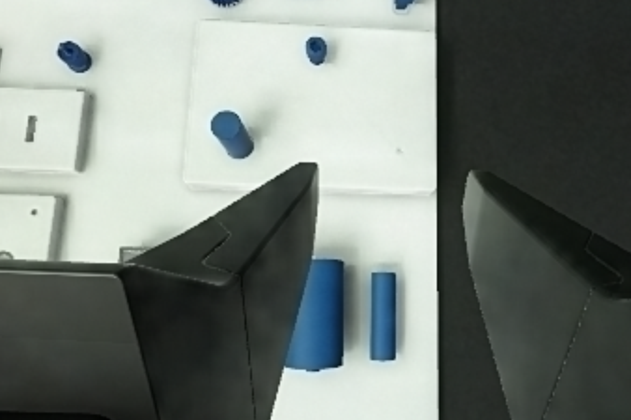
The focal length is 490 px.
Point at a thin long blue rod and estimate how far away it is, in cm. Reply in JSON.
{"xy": [387, 280], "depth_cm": 28.5}
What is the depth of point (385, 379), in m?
0.29
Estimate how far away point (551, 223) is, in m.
0.08
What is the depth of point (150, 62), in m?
0.31
